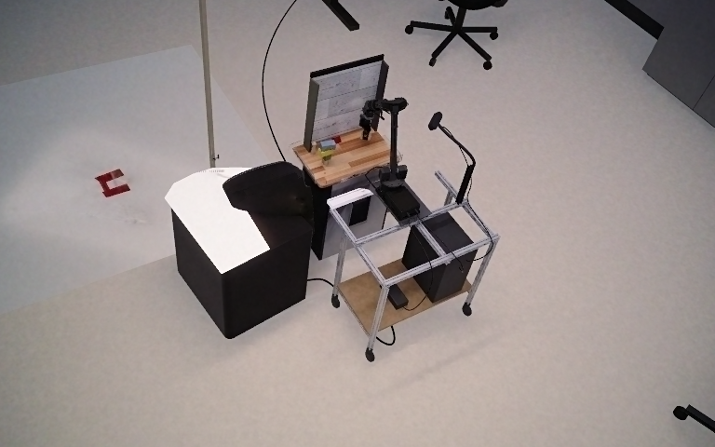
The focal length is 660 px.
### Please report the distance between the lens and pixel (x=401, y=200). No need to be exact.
2.6 m

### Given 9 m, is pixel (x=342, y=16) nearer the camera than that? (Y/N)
Y

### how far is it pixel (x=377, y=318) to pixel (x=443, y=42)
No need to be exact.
2.3 m

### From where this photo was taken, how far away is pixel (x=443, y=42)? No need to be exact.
4.3 m

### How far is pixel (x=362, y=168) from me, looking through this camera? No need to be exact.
2.8 m

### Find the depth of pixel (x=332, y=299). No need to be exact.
2.9 m

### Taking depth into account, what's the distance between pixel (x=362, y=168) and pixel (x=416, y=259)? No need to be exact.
0.5 m

